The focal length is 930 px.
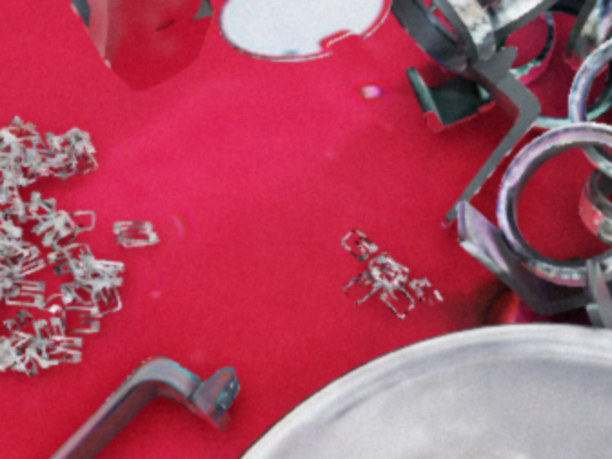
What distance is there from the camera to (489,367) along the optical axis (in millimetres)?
334

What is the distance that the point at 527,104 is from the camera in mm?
405

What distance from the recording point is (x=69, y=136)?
443 millimetres

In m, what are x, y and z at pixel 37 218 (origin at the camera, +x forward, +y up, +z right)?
(0.421, 0.005, -0.114)

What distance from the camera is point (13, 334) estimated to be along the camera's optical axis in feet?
1.31

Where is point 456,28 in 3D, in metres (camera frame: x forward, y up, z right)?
(0.394, 0.087, 0.065)

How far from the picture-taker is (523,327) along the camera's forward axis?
33.3 cm

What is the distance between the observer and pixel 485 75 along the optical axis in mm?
410

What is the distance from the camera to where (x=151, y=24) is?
8.31 inches

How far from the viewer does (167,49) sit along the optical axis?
0.805ft
